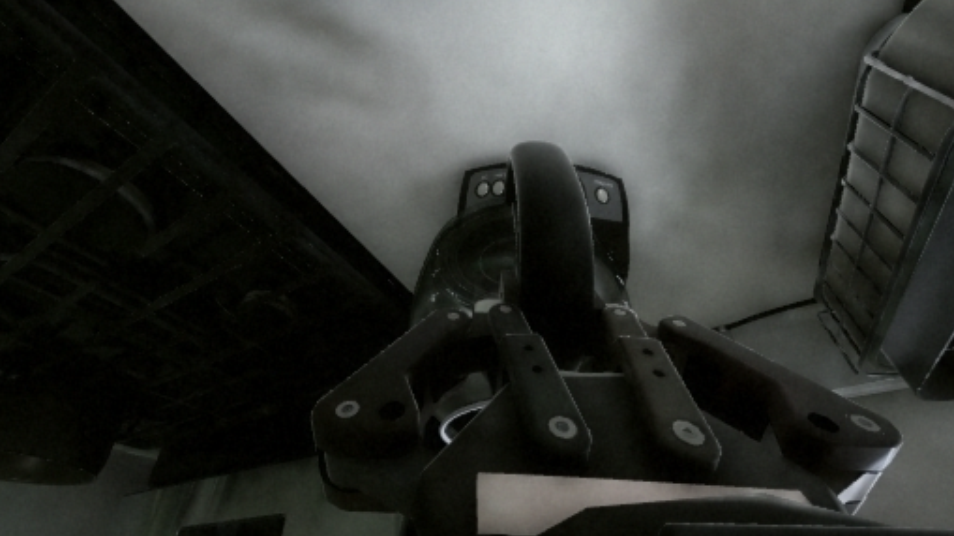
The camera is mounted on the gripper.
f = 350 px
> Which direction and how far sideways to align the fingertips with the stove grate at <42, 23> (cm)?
28.2 centimetres to the left
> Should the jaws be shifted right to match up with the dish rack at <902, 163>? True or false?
true
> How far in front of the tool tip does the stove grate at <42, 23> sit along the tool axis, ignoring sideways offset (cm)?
8.9 centimetres
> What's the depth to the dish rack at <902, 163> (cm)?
20.2 centimetres
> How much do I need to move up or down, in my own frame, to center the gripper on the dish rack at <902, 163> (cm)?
5.4 centimetres up
